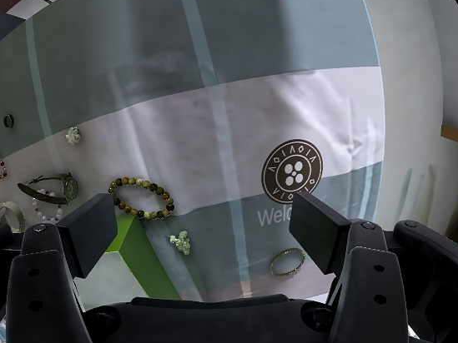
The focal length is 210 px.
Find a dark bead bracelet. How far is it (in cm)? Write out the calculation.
Position in the image: (156, 188)
Endpoints: (107, 190), (174, 207)
Span in the image = sqrt((174 - 107)**2 + (207 - 190)**2) = 69 px
Real span ~ 8.1 cm
Distance = focal length * real span / span in the image = 210 * 8.1 / 69 = 24.7 cm
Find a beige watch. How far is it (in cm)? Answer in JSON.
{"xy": [17, 210], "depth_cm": 23.8}
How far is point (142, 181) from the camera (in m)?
0.228
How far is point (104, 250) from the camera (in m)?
0.077
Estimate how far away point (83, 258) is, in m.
0.060
